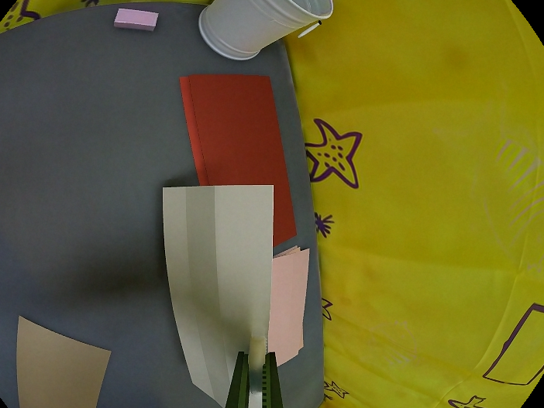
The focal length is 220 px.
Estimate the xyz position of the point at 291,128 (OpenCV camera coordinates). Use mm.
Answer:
(27, -103, 294)

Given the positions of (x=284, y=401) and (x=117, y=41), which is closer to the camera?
(x=117, y=41)

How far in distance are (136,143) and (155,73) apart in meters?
0.07

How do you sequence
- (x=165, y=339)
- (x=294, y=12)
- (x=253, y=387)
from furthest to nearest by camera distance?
(x=165, y=339) > (x=294, y=12) > (x=253, y=387)

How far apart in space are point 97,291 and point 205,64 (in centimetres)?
25.8

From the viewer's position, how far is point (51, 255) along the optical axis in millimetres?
124

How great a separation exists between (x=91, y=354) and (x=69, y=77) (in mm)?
276

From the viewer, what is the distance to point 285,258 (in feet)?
0.99

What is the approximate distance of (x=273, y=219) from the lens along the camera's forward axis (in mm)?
283

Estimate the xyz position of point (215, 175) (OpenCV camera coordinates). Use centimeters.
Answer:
(-5.8, -3.0, 22.4)

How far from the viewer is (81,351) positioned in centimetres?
13.4

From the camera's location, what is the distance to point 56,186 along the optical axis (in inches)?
4.96

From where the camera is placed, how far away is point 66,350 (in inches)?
4.78

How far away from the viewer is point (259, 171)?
0.26 metres

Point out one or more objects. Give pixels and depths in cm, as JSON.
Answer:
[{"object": "pink eraser", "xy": [135, 23], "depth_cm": 13.6}, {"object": "white bucket", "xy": [250, 18], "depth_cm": 15.3}, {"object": "beige envelope", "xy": [71, 361], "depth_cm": 12.3}, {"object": "red envelope", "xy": [187, 110], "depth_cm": 19.9}]

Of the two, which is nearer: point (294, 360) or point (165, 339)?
point (165, 339)

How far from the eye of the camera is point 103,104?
0.14m

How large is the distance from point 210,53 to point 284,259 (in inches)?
10.86
